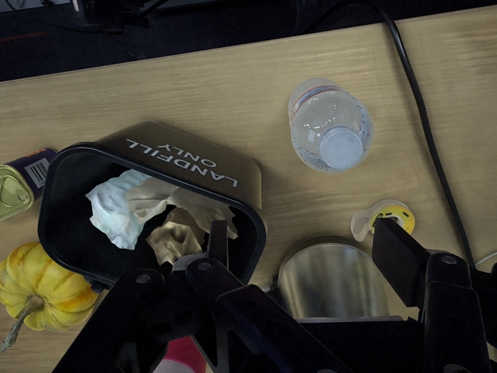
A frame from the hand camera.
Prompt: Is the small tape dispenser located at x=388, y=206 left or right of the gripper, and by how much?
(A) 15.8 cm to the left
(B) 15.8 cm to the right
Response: (B) 15.8 cm to the right

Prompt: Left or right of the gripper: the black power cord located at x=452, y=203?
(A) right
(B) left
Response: (A) right

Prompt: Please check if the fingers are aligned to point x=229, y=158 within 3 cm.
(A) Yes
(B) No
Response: (B) No

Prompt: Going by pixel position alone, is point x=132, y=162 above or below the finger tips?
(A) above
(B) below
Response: (A) above

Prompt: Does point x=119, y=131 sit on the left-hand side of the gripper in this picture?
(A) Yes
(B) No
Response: (A) Yes

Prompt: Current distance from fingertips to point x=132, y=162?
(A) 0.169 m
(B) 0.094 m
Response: (A) 0.169 m

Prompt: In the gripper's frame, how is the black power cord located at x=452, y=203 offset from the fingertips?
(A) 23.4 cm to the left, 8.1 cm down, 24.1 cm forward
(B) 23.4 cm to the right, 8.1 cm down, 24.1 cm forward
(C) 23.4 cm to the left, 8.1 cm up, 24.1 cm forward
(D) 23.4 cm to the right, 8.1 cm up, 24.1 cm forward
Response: (B) 23.4 cm to the right, 8.1 cm down, 24.1 cm forward

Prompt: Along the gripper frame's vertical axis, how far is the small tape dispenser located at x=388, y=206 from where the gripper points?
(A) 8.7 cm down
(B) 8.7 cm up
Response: (A) 8.7 cm down

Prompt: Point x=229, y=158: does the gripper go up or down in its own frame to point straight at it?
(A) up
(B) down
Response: (B) down

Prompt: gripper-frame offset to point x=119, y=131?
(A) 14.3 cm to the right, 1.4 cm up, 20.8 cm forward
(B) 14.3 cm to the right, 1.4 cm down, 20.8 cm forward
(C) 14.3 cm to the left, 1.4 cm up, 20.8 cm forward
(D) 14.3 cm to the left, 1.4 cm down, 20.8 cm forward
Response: (C) 14.3 cm to the left, 1.4 cm up, 20.8 cm forward

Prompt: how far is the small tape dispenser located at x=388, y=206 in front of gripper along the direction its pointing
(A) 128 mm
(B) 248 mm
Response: (B) 248 mm

